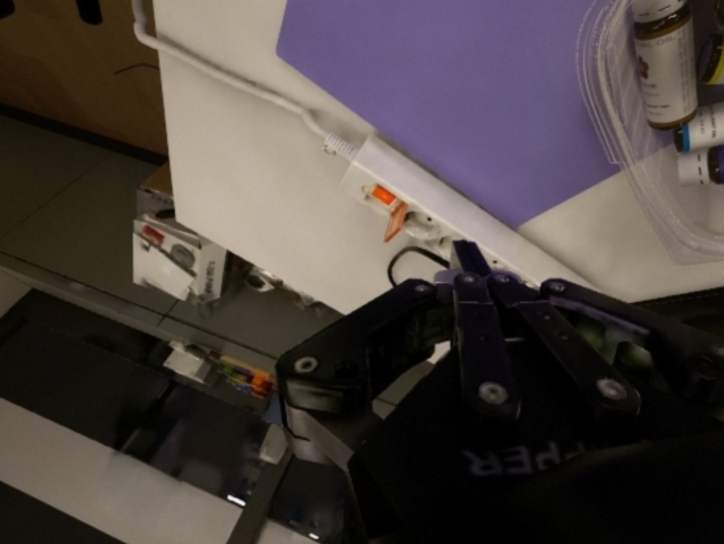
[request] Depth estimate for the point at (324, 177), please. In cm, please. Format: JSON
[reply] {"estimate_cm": 38.9}
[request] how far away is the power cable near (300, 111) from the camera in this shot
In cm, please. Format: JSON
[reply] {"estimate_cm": 31.3}
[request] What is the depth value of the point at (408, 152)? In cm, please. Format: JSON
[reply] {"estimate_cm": 30.0}
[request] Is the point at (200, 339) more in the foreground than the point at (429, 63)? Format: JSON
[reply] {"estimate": false}
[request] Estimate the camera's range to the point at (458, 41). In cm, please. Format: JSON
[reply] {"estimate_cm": 20.5}
